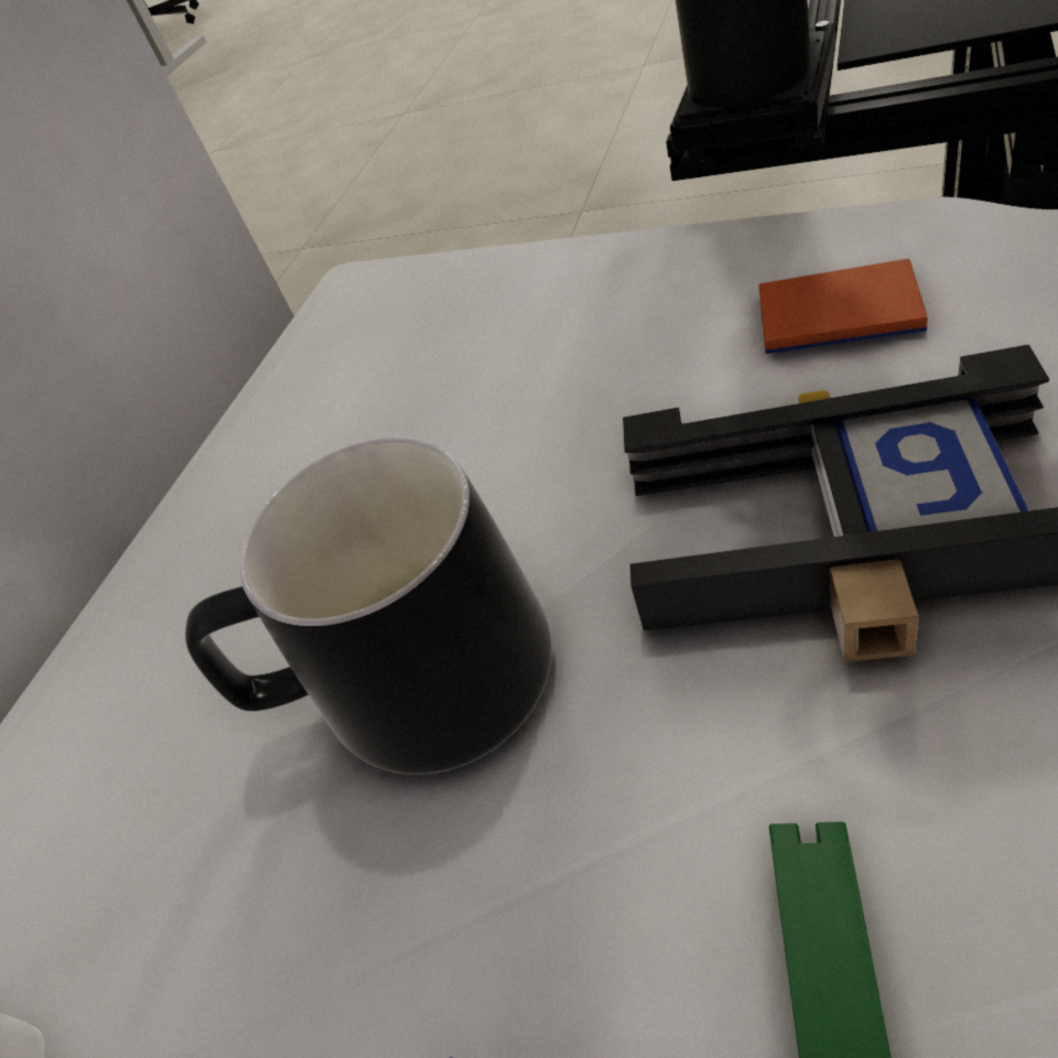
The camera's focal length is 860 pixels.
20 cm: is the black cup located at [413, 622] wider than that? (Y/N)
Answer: N
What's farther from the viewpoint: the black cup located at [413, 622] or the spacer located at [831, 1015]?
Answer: black cup
